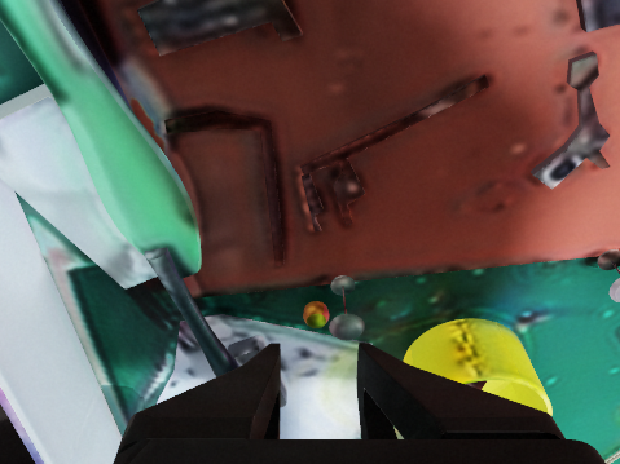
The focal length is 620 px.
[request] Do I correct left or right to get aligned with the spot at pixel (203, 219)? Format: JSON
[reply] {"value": "left"}
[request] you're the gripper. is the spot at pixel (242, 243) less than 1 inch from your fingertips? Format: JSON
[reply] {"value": false}
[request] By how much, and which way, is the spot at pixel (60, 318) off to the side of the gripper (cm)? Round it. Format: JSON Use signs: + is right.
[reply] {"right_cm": -8}
